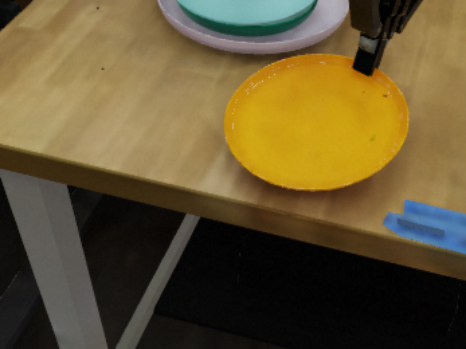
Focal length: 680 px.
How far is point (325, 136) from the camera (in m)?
0.649
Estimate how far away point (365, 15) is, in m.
0.627
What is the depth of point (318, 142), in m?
0.645
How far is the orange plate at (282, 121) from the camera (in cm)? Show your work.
Actual span ≈ 17.9 cm
Opposite edges: (224, 122), (409, 122)
Span in pixels = 409 − 224 = 185 px
Depth = focal length × actual span / span in pixels = 680 × 17.9 / 185 = 65.8 cm
